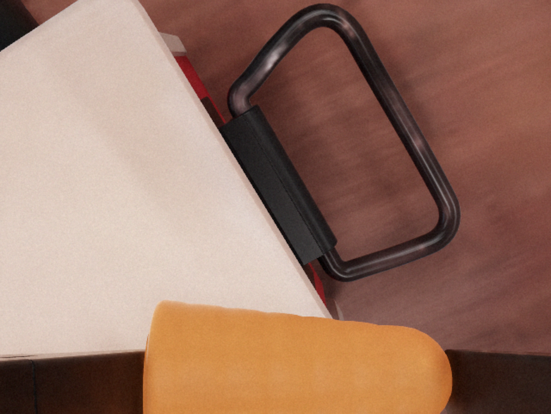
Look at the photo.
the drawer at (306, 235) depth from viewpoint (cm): 22
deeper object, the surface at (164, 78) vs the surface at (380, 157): surface at (380, 157)
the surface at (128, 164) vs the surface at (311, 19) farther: surface at (311, 19)
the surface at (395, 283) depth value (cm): 28
